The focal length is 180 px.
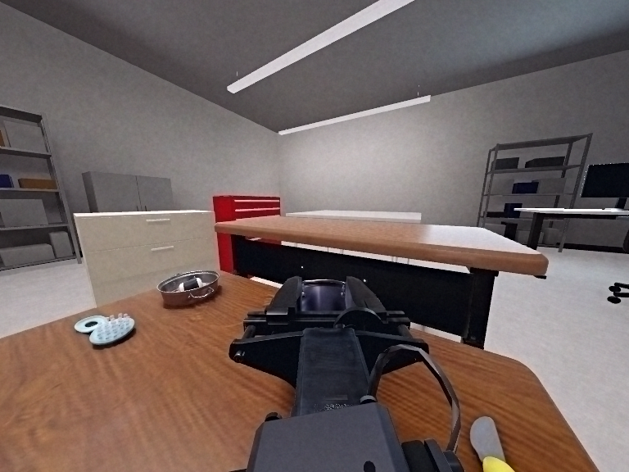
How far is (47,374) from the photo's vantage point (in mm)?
198

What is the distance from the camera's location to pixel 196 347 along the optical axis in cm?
23.5

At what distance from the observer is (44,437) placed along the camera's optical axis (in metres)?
0.144

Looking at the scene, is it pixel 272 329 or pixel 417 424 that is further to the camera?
pixel 417 424

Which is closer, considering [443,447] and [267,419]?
[267,419]

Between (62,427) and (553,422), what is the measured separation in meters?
0.411

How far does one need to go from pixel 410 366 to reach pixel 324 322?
0.564 feet

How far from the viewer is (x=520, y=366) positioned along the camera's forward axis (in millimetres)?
207

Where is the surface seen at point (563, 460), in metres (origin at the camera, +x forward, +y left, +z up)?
(0.132, -0.180, -0.162)

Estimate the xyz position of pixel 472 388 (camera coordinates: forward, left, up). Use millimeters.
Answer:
(184, -159, -153)

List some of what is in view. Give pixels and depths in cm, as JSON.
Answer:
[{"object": "shallow pot", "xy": [176, 298], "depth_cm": 31.8}, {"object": "light blue brush", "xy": [119, 332], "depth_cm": 24.6}, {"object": "toy knife", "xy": [490, 456], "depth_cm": 12.5}]

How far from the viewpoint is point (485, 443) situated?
0.444 feet

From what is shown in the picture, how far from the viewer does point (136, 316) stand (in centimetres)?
29.6

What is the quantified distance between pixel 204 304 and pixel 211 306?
19 mm

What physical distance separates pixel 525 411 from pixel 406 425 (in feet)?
0.366

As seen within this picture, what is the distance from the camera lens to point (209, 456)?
13.4 cm

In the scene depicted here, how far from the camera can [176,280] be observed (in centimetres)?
37.9

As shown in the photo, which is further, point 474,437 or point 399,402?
point 399,402
